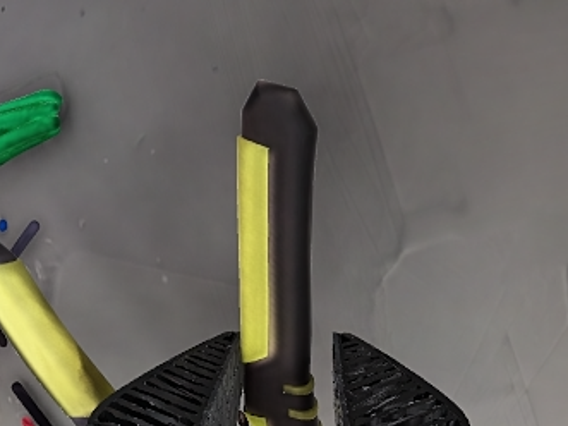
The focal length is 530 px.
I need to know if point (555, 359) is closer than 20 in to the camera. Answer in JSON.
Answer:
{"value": true}
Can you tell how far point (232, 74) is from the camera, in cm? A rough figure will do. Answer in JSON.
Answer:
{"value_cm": 21}
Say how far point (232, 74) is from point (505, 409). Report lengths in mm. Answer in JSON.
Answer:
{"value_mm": 183}
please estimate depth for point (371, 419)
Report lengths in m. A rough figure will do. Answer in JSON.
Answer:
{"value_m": 0.10}
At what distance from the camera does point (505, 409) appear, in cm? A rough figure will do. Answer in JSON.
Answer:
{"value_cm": 20}
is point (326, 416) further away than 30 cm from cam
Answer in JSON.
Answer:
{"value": false}
